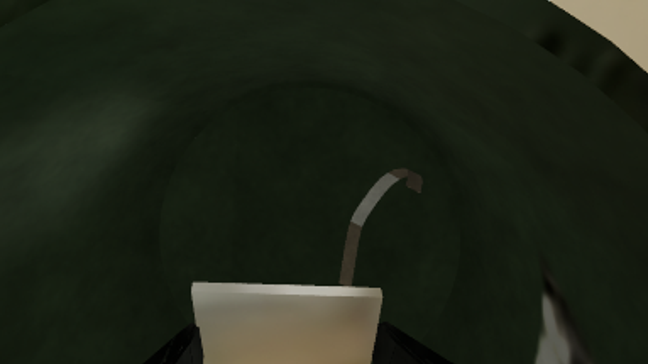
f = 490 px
Question: Could you estimate how far the thin curved strip at pixel (359, 214) is from the camera?
Answer: About 27.1 centimetres.

Question: Compute the depth of pixel (247, 132) in camera coordinates.
Answer: About 27.5 centimetres.

Question: What is the direct line distance between the small tan board at pixel (307, 341) and the thin curved strip at pixel (359, 214)?
Answer: About 14.6 centimetres.

Question: How far does the camera sit from pixel (359, 215)?
Answer: About 27.1 centimetres.

Question: How far from pixel (247, 132) is pixel (367, 273)?
Answer: About 10.2 centimetres.

